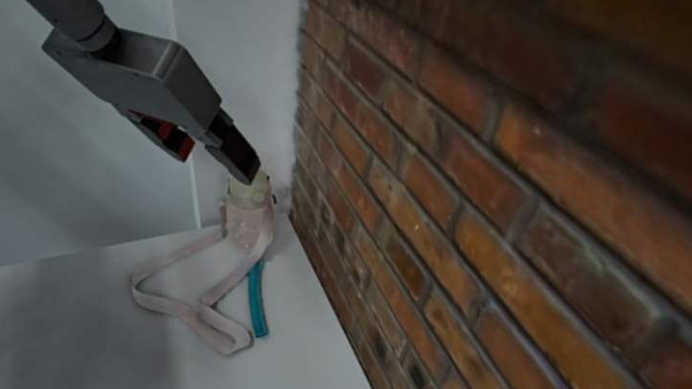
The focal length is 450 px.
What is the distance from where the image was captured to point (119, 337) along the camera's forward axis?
0.720 meters

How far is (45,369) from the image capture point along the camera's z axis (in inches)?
25.95

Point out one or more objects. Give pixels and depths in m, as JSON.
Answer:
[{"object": "pale pink strap", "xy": [201, 320], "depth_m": 0.767}, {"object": "teal blue strip", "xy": [255, 320], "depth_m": 0.774}, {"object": "translucent pale pink bottle", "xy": [240, 237], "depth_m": 0.874}]

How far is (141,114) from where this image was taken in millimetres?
540

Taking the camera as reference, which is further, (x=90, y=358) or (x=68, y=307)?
(x=68, y=307)

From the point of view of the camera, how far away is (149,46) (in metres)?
0.426

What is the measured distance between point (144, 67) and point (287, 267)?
550 mm

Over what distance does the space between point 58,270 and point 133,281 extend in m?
0.161

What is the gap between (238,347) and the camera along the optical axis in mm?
729

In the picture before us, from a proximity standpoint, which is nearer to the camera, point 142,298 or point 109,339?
point 109,339

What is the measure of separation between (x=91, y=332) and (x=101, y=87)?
1.475ft

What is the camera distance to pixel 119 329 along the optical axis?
2.397 ft

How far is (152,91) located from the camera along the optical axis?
17.68 inches

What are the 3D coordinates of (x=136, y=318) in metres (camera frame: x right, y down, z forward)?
(-0.374, 0.219, 0.753)

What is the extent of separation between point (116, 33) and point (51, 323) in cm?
56.2

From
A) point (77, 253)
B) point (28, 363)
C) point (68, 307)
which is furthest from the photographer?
point (77, 253)

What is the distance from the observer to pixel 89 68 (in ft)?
1.501

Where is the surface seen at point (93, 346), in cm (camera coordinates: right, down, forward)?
(-42.5, 25.4, 70.1)
